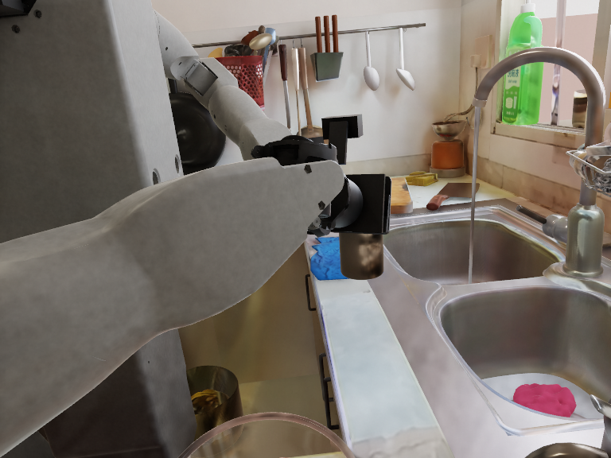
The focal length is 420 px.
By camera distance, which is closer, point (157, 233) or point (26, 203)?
point (157, 233)

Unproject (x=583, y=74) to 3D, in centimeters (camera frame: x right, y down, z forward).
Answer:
(39.9, -22.2, 60.4)

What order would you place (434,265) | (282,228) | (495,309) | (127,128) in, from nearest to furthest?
(282,228) → (127,128) → (495,309) → (434,265)

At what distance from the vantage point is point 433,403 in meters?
0.436

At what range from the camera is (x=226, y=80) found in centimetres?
102.2

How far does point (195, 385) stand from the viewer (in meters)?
1.516

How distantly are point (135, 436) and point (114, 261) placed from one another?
1.542 feet

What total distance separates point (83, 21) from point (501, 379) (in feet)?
2.500

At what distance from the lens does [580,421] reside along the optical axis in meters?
0.396

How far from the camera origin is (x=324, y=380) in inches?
29.91

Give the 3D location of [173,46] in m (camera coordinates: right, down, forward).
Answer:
(-0.274, -0.378, 0.873)

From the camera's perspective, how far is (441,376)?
0.475 m

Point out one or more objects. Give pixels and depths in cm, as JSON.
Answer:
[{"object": "hanging white scoop", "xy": [406, 79], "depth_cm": 133.2}, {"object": "grey tap", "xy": [585, 71], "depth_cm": 60.2}, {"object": "small steel bowl", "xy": [445, 128], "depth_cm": 134.3}, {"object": "orange canister", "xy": [453, 157], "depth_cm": 135.6}]

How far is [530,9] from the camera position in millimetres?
1038

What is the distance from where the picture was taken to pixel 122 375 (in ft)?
1.844

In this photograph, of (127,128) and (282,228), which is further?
(127,128)

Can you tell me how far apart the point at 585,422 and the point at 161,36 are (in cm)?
89.3

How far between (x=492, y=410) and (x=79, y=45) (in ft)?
1.842
